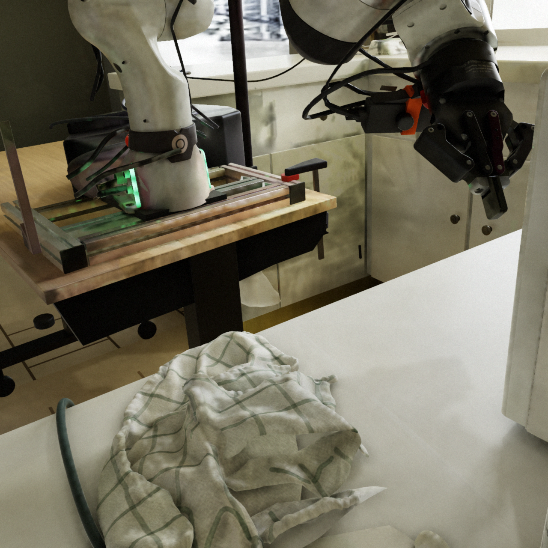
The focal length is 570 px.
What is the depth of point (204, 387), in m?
0.51
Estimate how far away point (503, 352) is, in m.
0.62
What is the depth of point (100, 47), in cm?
89.1
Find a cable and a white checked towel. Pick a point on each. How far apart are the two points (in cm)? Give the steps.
Cable: at (73, 480), depth ≈ 45.8 cm
White checked towel: at (247, 464), depth ≈ 43.5 cm
Gap across the image ≈ 14.3 cm
Depth gap = 45.8 − 43.5 = 2.3 cm
Distance = √(gap across the image² + depth gap²) = √(14.3² + 2.3²) = 14.5 cm
